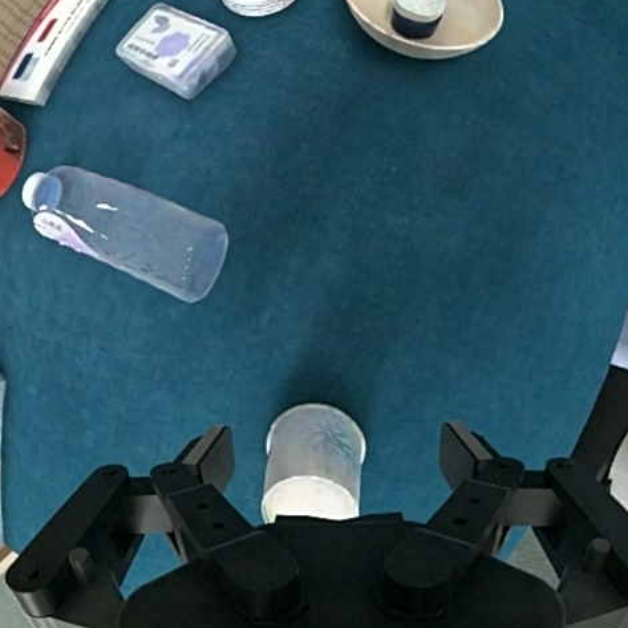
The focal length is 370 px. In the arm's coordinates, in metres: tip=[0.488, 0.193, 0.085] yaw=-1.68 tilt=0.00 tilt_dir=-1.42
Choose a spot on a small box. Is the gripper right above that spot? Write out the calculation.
Small box: pixel (163, 56)
Spot straight below the gripper: (334, 375)
Gap right in the image ≈ -0.126 m
Gap up in the image ≈ 0.242 m
Image right, in the arm's axes = (cos(yaw), sin(yaw)) = (cos(-1.68), sin(-1.68)) = (-0.109, -0.994)
Image up, in the arm's axes = (-sin(yaw), cos(yaw)) = (0.994, -0.109)
Move = gap right · image right + gap up · image up = -0.126 · (-0.109, -0.994) + 0.242 · (0.994, -0.109) = (0.254, 0.099) m
Target = tip + move = (0.488, 0.193) + (0.254, 0.099) = (0.742, 0.292) m
Length of the move = √(0.254² + 0.099²) = 0.273 m
Lined up (within 0.02 m)? 0.273 ≥ 0.02, so no
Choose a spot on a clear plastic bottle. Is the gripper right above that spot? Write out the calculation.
Clear plastic bottle: pixel (60, 199)
Spot straight below the gripper: (334, 375)
Gap right in the image ≈ -0.183 m
Gap up in the image ≈ 0.128 m
Image right, in the arm's axes = (cos(yaw), sin(yaw)) = (cos(-1.68), sin(-1.68)) = (-0.109, -0.994)
Image up, in the arm's axes = (-sin(yaw), cos(yaw)) = (0.994, -0.109)
Move = gap right · image right + gap up · image up = -0.183 · (-0.109, -0.994) + 0.128 · (0.994, -0.109) = (0.147, 0.168) m
Target = tip + move = (0.488, 0.193) + (0.147, 0.168) = (0.635, 0.361) m
Length of the move = √(0.147² + 0.168²) = 0.223 m
Lined up (within 0.02 m)? 0.223 ≥ 0.02, so no
